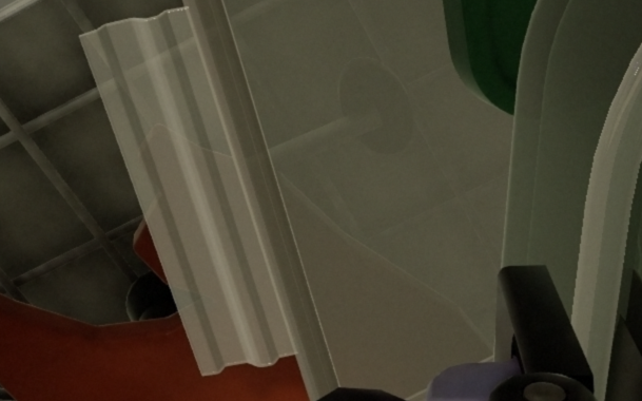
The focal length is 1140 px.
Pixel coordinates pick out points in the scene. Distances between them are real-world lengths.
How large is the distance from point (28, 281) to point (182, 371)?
0.07 m

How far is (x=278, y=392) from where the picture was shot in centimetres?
33.6

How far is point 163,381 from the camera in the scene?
329mm

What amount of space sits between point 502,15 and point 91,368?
0.495 feet

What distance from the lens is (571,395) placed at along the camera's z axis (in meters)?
0.12

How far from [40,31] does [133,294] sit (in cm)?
8.8

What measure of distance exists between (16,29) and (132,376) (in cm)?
10.4

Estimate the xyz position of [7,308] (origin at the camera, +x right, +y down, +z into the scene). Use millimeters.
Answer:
(-86, 30, 312)

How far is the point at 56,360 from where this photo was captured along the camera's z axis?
32.0 centimetres

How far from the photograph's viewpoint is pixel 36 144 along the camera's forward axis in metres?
0.34

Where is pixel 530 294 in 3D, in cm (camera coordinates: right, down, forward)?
(2.8, 1.3, 15.2)

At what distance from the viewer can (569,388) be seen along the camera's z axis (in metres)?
0.12

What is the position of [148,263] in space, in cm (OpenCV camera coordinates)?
(-4.6, 1.7, 30.6)

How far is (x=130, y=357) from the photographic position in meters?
0.32

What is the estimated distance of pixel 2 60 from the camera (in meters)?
0.32

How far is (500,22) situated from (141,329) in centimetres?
13.1

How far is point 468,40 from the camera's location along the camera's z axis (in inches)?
10.86
